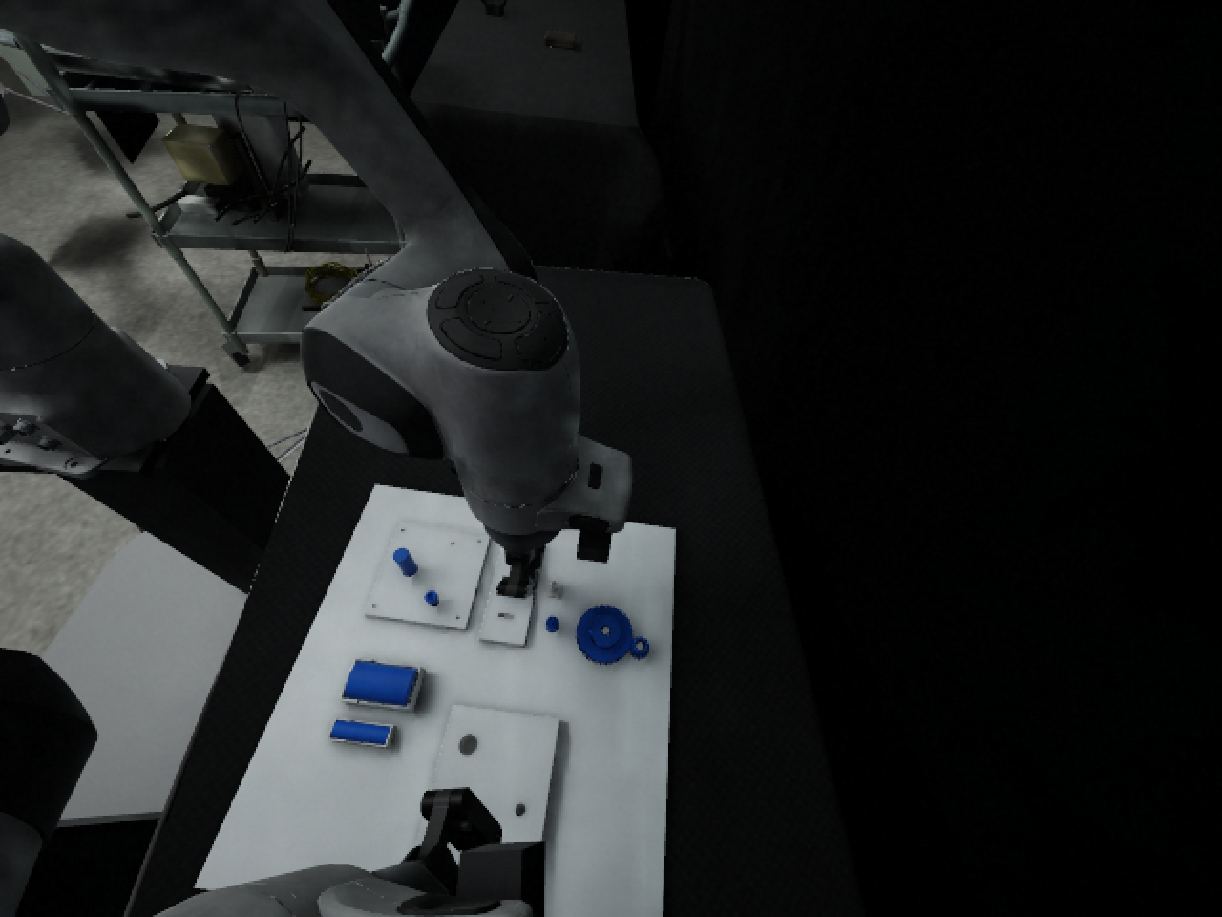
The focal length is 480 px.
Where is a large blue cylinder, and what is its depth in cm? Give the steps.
Pixel: (396, 681)
Opposite edges: (347, 679), (412, 687)
Size in the image = sqrt((412 - 347)^2 + (687 - 679)^2) = 65 px
Physical size ≈ 6.1 cm
Depth = focal length * physical size / size in the image = 480 * 6.1 / 65 = 45.0 cm
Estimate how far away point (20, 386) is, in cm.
49.3
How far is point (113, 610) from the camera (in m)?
0.948
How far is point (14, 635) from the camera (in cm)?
115.7
